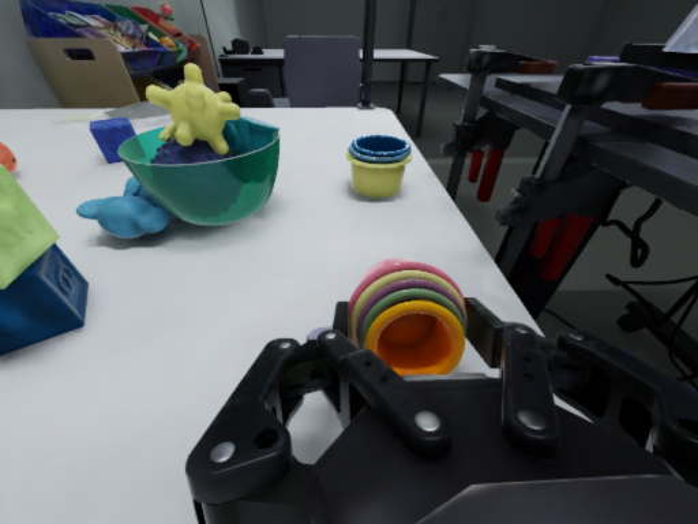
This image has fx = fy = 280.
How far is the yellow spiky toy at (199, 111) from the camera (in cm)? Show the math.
Real span ≈ 6.8 cm
Endpoints: (167, 131), (228, 95)
Span in the image = √((228 − 167)² + (131 − 95)²) = 71 px
Distance = focal length × real span ÷ span in the image = 280 × 6.8 ÷ 71 = 26.8 cm
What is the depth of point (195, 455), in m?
0.066
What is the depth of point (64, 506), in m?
0.130
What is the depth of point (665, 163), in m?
0.174
